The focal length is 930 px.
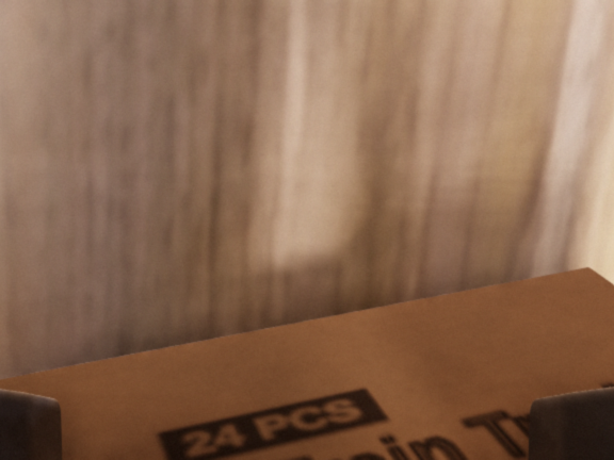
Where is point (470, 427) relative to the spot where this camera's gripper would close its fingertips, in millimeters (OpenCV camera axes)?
(25, 2, 11)

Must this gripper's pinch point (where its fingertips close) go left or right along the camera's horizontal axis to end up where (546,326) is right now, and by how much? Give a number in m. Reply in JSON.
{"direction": "right", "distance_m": 0.042}

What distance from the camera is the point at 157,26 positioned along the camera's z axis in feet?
0.535

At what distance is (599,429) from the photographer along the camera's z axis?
3.88 inches

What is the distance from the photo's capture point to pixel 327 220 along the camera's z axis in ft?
0.614

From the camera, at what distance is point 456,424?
0.439ft

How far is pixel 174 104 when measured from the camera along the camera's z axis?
16.9cm

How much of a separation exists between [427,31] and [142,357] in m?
0.084

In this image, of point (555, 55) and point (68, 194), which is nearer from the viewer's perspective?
point (68, 194)

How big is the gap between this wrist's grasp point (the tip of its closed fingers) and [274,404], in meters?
0.016

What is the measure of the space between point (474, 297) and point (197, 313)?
54mm

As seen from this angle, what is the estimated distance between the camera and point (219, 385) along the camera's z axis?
0.142 metres

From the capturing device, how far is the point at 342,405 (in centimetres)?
13.8

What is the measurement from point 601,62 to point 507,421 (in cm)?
9.5

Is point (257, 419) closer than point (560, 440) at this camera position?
No

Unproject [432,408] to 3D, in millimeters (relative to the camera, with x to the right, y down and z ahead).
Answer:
(18, 26, 137)

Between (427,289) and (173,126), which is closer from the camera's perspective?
(173,126)

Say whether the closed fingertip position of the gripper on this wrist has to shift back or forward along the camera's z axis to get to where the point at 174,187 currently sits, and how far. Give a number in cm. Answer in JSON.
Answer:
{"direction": "forward", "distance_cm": 5.2}

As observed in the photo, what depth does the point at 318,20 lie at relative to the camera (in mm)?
173

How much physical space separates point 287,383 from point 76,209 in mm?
54

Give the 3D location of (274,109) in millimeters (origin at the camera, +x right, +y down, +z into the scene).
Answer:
(-6, -23, 176)

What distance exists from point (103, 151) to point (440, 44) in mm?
69

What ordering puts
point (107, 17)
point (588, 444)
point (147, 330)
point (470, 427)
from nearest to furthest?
point (588, 444), point (470, 427), point (107, 17), point (147, 330)

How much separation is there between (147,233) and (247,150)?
0.024m

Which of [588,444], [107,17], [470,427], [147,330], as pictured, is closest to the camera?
[588,444]

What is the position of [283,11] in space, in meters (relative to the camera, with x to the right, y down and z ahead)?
(-0.004, -0.040, 0.170)

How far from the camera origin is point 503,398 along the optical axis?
139 mm
